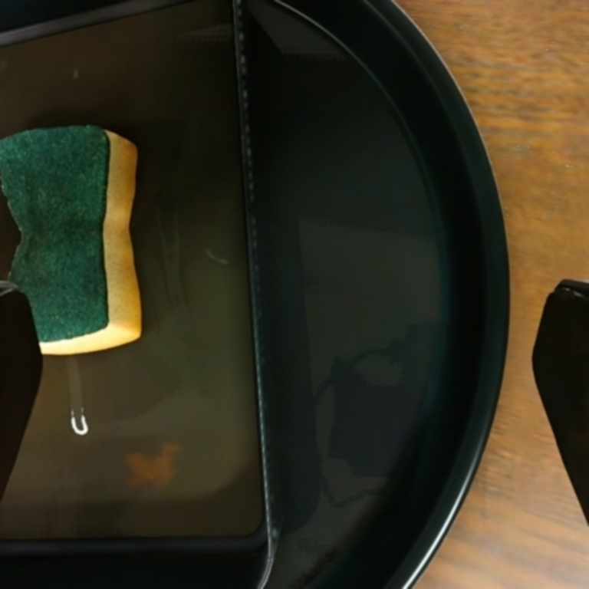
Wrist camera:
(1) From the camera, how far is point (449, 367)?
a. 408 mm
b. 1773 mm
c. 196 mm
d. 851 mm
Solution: c
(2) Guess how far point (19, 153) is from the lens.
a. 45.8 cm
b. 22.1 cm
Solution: b
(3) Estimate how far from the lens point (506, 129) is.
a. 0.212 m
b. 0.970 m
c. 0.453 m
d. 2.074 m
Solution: a
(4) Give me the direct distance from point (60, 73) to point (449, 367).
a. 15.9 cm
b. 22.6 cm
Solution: b
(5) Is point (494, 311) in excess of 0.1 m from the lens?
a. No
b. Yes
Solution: b
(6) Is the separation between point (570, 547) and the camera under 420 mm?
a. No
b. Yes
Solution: b
